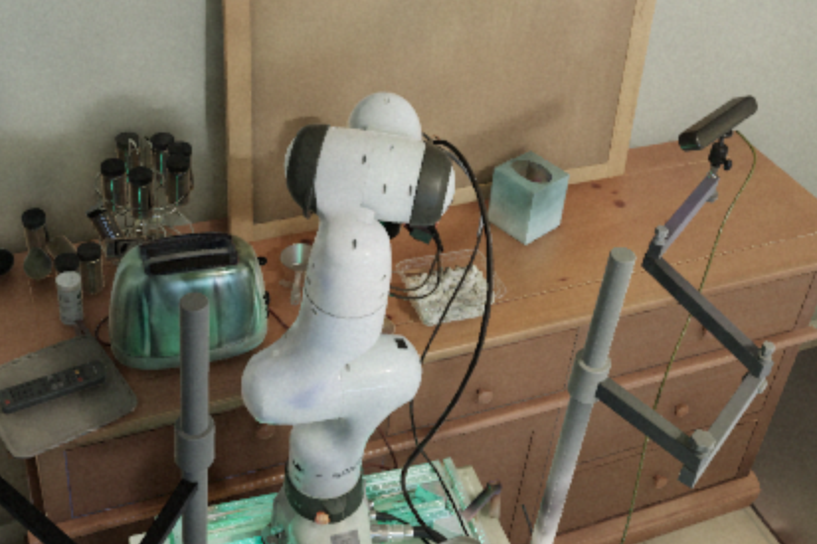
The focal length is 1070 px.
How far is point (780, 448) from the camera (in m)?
2.935
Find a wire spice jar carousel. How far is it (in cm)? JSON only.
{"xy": [155, 220], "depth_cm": 209.3}
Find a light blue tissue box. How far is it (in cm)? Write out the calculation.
Position in the image: (517, 208)
Edges: (518, 240), (535, 154)
Apparent span = sqrt((535 - 518)^2 + (240 - 154)^2) = 88 px
Physical span: about 18.5 cm
Depth = focal length * physical span / apparent span = 1070 * 18.5 / 88 = 224.9 cm
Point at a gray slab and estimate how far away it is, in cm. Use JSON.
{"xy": [95, 400], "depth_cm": 174.9}
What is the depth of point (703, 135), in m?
1.564
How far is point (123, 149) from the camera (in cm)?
198.3
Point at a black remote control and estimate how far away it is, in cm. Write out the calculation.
Position in the image: (60, 380)
Edges: (0, 403), (106, 370)
Apparent span = sqrt((106 - 0)^2 + (403 - 370)^2) = 111 px
Physical span: about 17.1 cm
Depth = focal length * physical span / apparent span = 1070 * 17.1 / 111 = 164.8 cm
